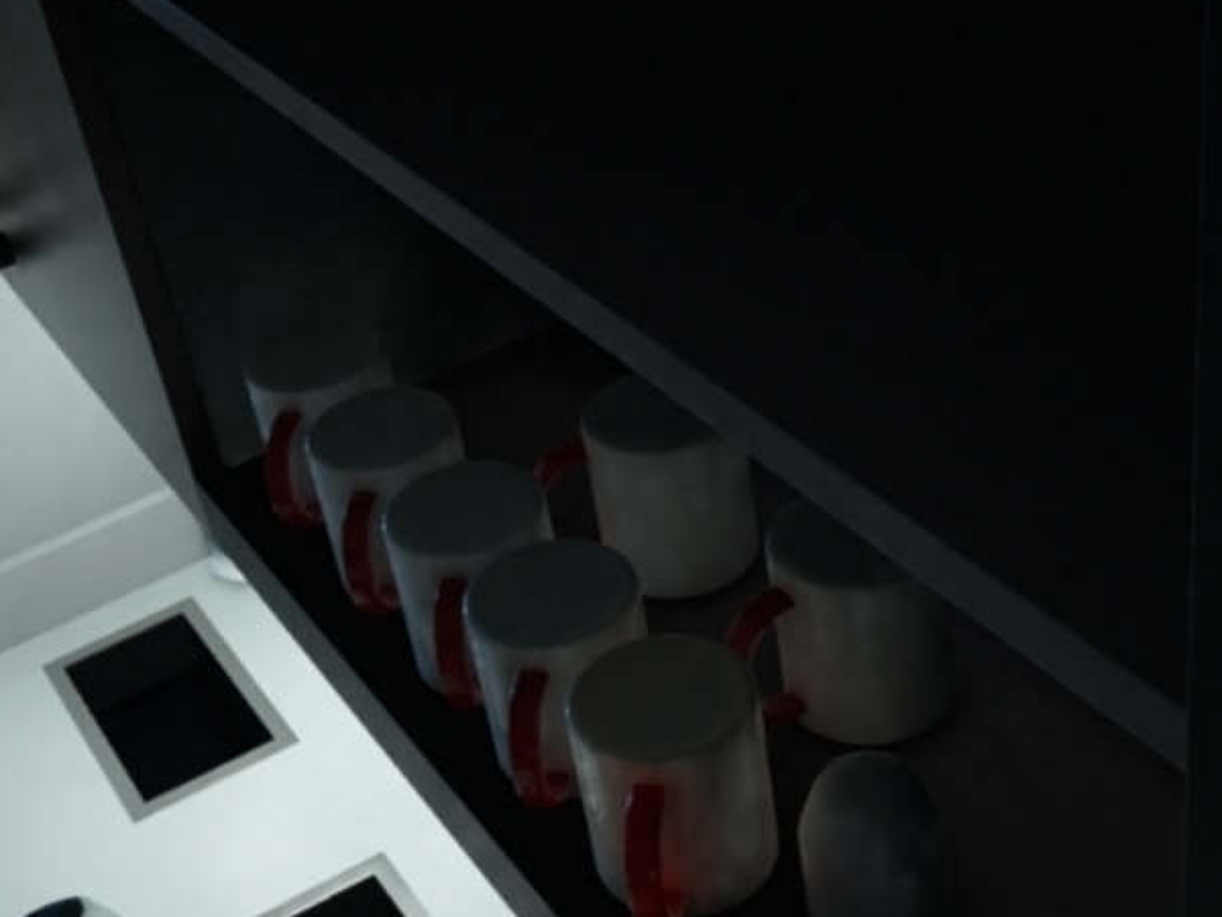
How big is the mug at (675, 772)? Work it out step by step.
True span ≈ 12.3 cm
Edges: (648, 635), (704, 916)
Span in the image = √((704 - 648)² + (916 - 635)²) = 287 px
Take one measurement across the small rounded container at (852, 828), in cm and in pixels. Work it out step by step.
True span ≈ 5.8 cm
Edges: (802, 859), (946, 846)
Span in the image = √((946 - 802)² + (859 - 846)²) = 145 px
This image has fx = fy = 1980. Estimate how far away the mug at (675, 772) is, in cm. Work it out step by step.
Depth = focal length × true span / span in the image = 1980 × 12.3 / 287 = 84.9 cm
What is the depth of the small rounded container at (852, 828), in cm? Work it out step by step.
Depth = focal length × true span / span in the image = 1980 × 5.8 / 145 = 79.2 cm
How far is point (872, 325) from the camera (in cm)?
56.4
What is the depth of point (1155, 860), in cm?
83.2
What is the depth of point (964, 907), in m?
0.833
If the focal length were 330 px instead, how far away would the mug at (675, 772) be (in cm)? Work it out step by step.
Depth = focal length × true span / span in the image = 330 × 12.3 / 287 = 14.1 cm
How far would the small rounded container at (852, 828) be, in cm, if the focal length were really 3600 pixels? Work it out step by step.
Depth = focal length × true span / span in the image = 3600 × 5.8 / 145 = 144.0 cm
